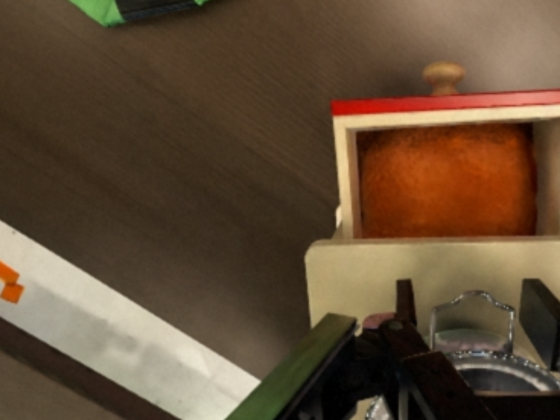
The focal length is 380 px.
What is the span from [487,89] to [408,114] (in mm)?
112

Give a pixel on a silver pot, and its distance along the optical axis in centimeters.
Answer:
[483, 343], 14.5 centimeters

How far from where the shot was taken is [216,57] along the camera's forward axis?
28.4 centimetres

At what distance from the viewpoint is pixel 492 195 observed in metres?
0.179

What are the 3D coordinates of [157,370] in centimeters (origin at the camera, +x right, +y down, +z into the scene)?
(-33.5, 50.8, 130.3)

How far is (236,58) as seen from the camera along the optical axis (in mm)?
280

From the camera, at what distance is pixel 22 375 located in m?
0.213

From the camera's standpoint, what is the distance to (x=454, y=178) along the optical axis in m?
0.182

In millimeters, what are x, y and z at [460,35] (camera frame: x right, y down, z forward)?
(120, -114, 230)

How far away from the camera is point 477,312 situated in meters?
0.159

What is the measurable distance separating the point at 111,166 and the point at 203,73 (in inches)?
3.84

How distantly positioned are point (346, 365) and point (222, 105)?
0.730 ft

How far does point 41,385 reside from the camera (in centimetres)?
21.1

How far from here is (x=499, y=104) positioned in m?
0.151

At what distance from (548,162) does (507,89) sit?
0.280 feet
